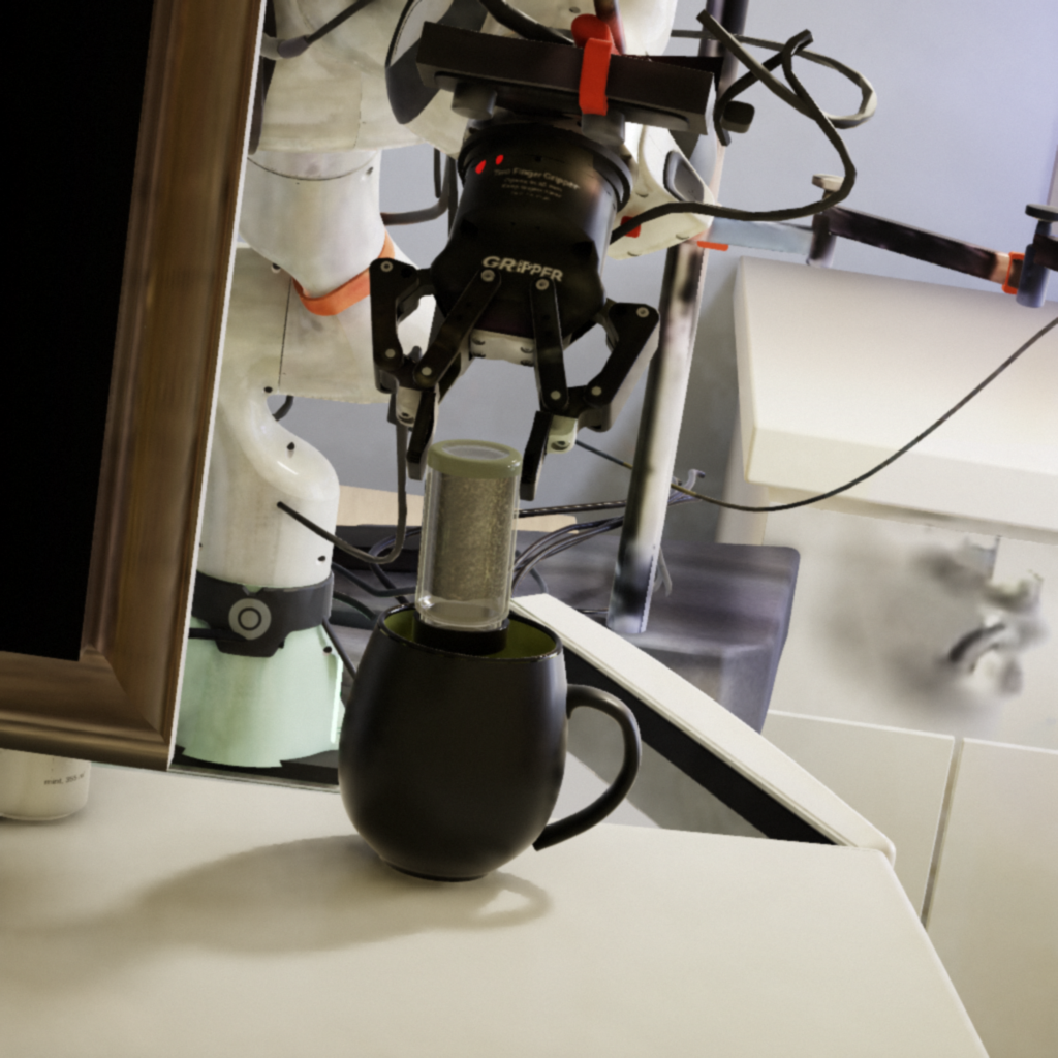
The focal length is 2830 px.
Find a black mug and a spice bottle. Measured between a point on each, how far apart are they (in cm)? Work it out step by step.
Black mug: at (457, 760), depth ≈ 126.9 cm
Spice bottle: at (456, 533), depth ≈ 127.7 cm
Difference in the image plane ≈ 10.2 cm
Depth difference = 127.7 - 126.9 = 0.8 cm
Total distance = √(difference in the image plane² + depth difference²) = √(10.2² + 0.8²) = 10.2 cm
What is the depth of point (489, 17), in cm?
141.0
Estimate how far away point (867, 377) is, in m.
3.153
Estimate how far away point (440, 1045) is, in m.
1.134
